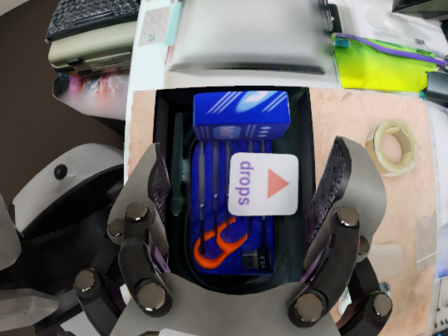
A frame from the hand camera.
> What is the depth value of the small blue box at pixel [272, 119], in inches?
Roughly 6.8 in from the viewpoint.
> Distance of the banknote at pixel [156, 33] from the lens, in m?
Around 0.278 m.
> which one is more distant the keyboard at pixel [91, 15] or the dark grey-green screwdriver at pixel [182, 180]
The keyboard sits farther back.
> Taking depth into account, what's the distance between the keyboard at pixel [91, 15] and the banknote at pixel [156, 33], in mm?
Approximately 354 mm.
